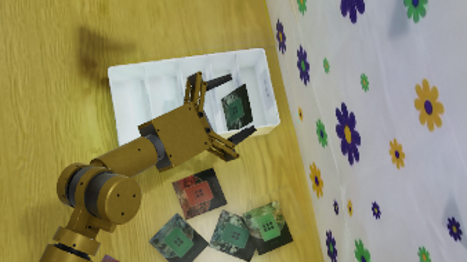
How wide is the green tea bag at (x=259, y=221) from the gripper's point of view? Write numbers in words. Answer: seventy-eight millimetres
